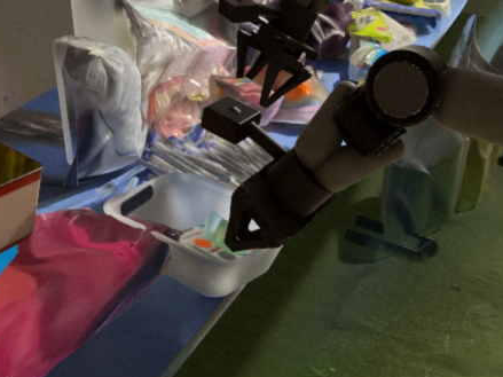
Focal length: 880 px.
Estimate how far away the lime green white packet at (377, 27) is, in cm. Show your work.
Actual span ≈ 14.6 cm
Edges: (350, 18), (414, 41)
Span in the image = √((414 − 350)² + (41 − 18)²) = 68 px
Distance = focal length × actual span / span in the image = 880 × 14.6 / 68 = 188.9 cm
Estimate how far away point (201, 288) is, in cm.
107.6
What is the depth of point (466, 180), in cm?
290.0
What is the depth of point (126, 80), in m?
1.25
